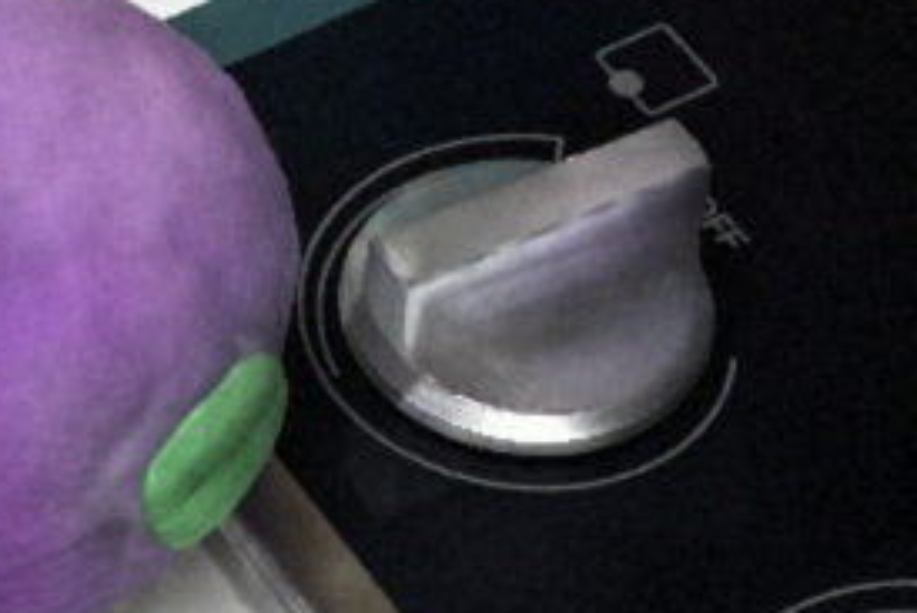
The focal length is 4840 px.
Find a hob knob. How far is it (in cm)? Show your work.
Position in the image: (466, 303)
Opposite edges: (348, 347), (702, 268)
Size in the image = √((702 - 348)² + (347 - 268)²) = 363 px
Actual size ≈ 4.1 cm
Depth = focal length × actual size / size in the image = 4840 × 4.1 / 363 = 54.7 cm
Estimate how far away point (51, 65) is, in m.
0.497
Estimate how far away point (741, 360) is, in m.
0.546
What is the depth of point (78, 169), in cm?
49.0
